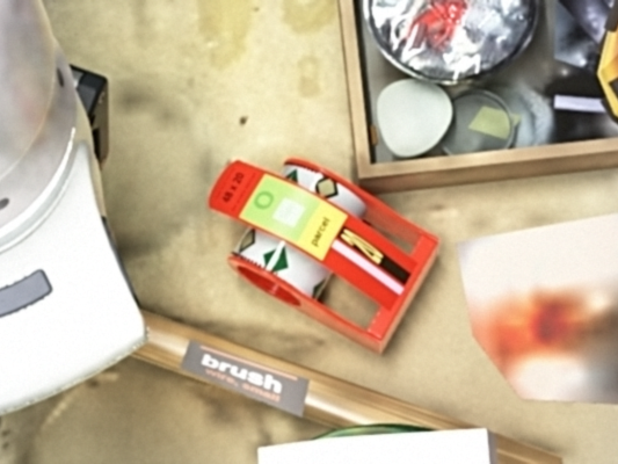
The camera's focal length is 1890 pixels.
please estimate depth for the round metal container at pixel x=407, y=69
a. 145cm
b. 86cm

b.

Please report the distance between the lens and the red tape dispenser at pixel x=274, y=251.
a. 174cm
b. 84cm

b.

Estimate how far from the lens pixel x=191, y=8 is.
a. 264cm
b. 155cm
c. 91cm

c.

